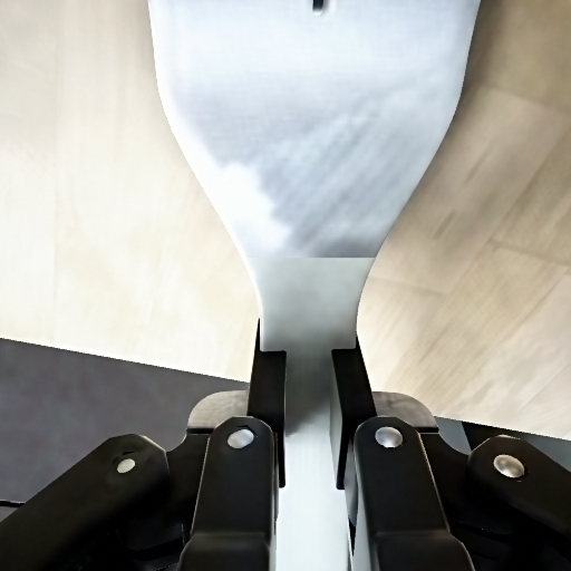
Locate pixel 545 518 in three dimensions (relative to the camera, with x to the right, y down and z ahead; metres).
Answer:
(0.038, 0.034, 0.070)

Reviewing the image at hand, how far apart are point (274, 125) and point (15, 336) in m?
0.14

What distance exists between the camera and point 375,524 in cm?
6.9

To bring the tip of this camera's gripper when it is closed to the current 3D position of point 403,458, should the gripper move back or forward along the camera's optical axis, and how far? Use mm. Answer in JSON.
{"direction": "back", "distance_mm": 49}

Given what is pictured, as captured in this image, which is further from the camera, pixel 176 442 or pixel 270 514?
pixel 176 442

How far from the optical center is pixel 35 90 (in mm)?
125

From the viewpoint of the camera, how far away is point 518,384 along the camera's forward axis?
0.682 feet

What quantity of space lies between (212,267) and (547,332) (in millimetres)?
132

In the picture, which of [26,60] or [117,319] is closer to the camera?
[26,60]

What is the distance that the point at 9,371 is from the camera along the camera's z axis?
1.331ft

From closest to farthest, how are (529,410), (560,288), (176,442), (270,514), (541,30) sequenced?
(270,514) → (541,30) → (560,288) → (529,410) → (176,442)

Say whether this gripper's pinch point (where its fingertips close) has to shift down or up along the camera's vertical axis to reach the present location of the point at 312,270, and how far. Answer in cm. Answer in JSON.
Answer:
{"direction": "up", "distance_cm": 2.0}

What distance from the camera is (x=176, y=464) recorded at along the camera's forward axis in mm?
85

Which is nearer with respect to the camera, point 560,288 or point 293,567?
point 293,567

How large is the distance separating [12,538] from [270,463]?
0.04 meters

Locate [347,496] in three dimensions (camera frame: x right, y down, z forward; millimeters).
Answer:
(12, 42, 95)

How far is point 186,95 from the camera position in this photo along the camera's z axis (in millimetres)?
97

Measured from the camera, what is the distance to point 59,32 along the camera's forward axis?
0.12m

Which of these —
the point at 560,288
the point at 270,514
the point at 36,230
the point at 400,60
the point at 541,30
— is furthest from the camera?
the point at 560,288

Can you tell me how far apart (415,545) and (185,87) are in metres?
0.09

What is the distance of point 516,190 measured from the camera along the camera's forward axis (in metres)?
0.15

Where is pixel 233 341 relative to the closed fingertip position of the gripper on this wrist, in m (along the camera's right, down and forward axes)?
(-0.025, 0.005, 0.058)

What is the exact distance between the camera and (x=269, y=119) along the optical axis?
0.10 meters

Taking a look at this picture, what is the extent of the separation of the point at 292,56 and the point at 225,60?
13 millimetres

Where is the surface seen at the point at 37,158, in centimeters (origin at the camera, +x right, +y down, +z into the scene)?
(-7.1, -3.6, 13.7)

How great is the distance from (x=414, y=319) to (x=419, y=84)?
0.333 feet

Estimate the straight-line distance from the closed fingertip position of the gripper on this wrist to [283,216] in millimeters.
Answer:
41
